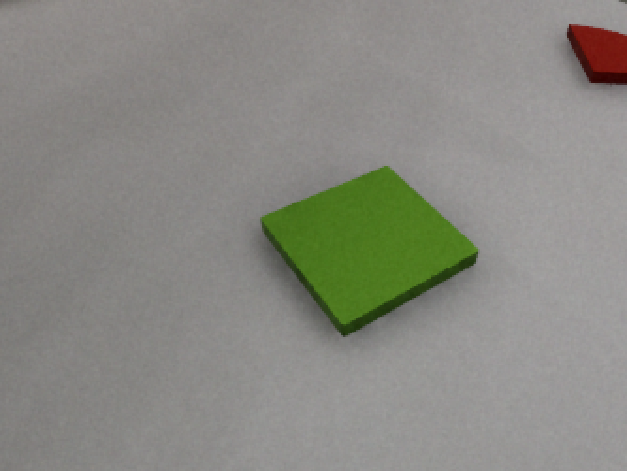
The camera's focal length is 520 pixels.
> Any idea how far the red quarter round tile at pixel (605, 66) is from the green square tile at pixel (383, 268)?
~0.082 m.
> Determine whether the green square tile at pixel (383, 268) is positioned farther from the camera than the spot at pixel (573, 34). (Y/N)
N.
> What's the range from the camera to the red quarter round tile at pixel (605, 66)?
~0.114 m.
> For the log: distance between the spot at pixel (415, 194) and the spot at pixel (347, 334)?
~0.028 m.
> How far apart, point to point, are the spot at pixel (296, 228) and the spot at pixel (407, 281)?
~0.020 m.
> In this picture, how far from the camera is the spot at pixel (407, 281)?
~0.073 m.
